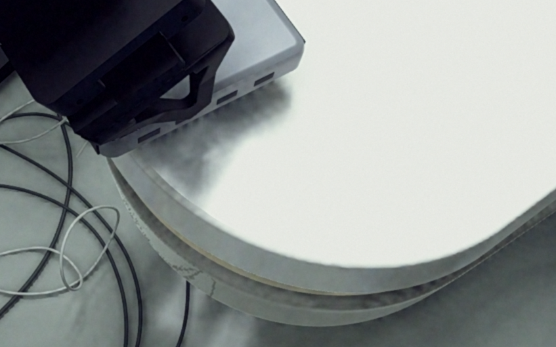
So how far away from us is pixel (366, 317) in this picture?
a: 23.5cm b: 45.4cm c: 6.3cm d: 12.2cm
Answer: b
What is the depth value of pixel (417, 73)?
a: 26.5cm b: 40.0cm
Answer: b
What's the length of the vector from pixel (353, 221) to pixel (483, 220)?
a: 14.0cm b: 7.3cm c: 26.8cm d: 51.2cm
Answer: b
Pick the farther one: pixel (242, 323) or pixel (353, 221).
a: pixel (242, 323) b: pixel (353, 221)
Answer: a
